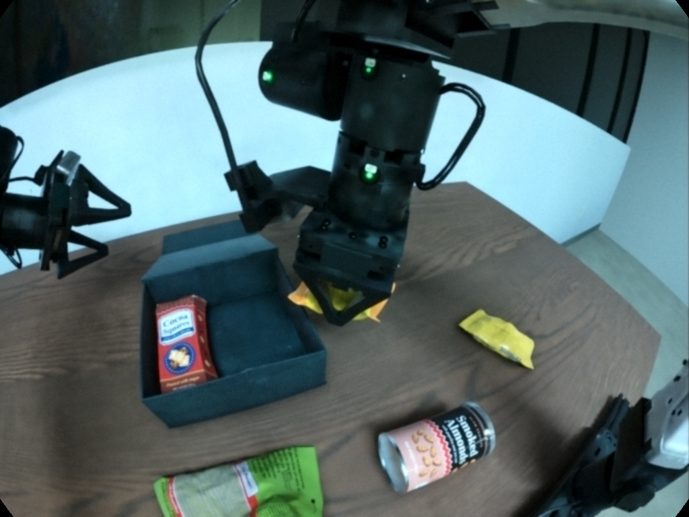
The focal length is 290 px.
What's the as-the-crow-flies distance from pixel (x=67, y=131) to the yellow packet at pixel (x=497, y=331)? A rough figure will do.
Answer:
87 cm
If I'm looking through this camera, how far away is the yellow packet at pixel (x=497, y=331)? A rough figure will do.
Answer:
38 cm
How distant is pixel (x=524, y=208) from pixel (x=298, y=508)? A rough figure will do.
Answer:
157 cm
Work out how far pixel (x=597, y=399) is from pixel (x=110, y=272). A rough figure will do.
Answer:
88 cm
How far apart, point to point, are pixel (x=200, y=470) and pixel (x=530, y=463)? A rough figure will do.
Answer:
38 cm
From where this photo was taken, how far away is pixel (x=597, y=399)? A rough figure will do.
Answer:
29 cm
